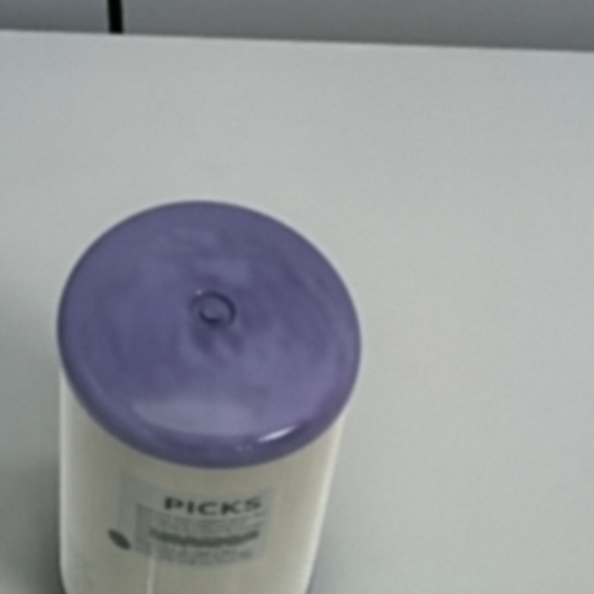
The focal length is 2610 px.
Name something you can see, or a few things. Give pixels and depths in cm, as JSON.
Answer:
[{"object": "tall cream canister", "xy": [227, 547], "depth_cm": 57.4}]

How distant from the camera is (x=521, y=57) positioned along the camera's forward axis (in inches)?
28.92

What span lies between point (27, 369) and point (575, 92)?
0.570ft

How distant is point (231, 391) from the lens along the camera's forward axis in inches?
21.34

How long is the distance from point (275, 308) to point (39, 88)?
0.634 feet

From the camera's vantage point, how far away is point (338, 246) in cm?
70.0

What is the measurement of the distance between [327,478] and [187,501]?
0.133ft

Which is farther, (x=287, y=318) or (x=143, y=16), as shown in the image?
(x=143, y=16)

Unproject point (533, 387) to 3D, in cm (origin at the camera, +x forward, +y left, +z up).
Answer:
(67.9, -6.2, -2.4)

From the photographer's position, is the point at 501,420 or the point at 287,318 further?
the point at 501,420

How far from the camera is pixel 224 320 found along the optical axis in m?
0.551

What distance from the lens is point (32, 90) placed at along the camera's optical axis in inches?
28.50

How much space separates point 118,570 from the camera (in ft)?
1.945

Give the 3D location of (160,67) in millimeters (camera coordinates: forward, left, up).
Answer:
(729, 38, 64)

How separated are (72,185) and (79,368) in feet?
0.556

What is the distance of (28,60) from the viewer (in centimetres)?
72.9

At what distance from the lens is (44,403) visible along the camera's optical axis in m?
0.672
